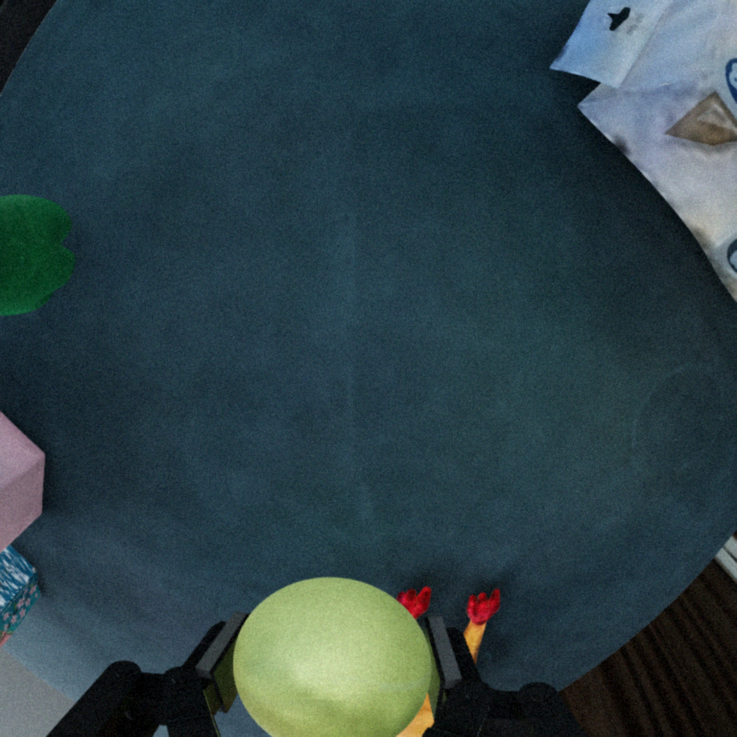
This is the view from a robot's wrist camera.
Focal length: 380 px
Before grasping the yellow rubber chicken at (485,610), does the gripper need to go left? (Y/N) N
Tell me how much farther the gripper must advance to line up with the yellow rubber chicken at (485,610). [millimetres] About 82 mm, forward only.
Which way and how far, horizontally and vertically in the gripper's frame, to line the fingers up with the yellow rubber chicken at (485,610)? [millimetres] Move 87 mm to the right and 56 mm down.
